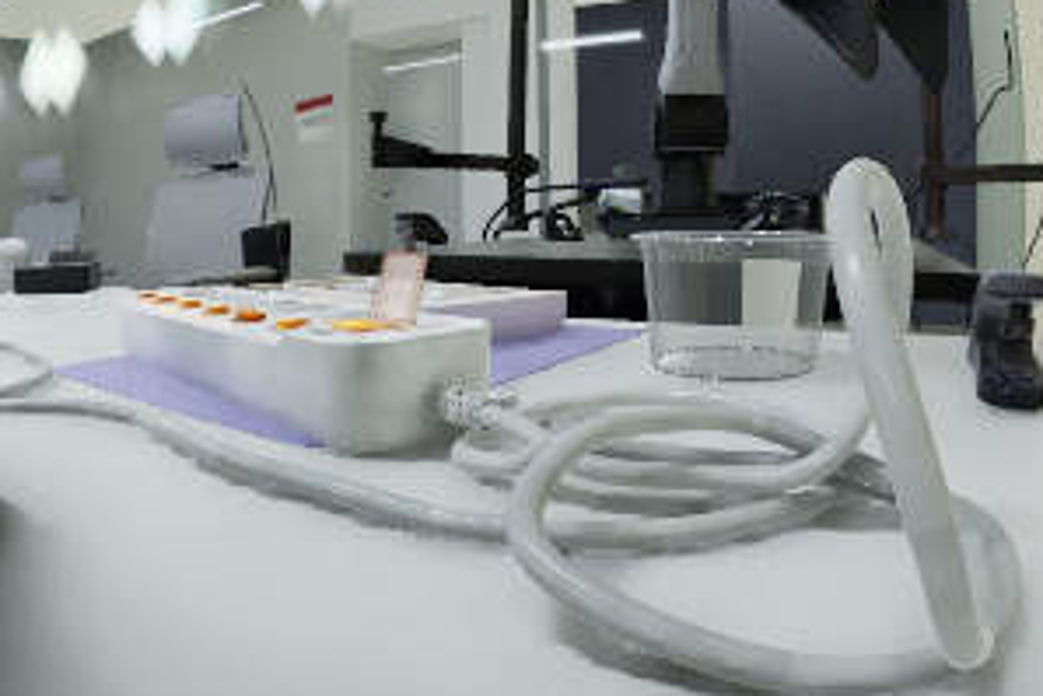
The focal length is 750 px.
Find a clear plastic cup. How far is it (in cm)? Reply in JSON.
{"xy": [743, 330], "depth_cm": 35.7}
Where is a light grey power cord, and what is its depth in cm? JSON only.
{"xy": [974, 620], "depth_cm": 8.9}
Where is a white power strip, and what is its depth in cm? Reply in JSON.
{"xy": [397, 379], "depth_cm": 25.4}
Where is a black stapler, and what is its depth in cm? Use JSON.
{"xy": [1009, 323], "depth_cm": 28.9}
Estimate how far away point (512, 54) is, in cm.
115.5
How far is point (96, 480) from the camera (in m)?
0.22
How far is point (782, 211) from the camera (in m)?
1.33
